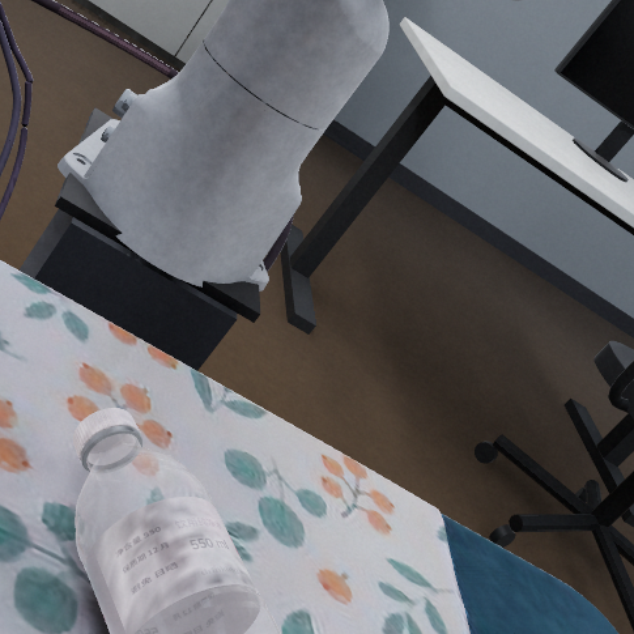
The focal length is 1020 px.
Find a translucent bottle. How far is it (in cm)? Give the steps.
Position in the image: (169, 519)
Opposite edges: (91, 583), (219, 517)
Size in the image = √((219 - 91)² + (583 - 517)²) = 144 px
Actual size ≈ 5.8 cm
Depth = focal length · actual size / size in the image = 1020 · 5.8 / 144 = 41.1 cm
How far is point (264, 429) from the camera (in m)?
0.644
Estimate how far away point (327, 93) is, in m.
0.702
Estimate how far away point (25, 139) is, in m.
0.874
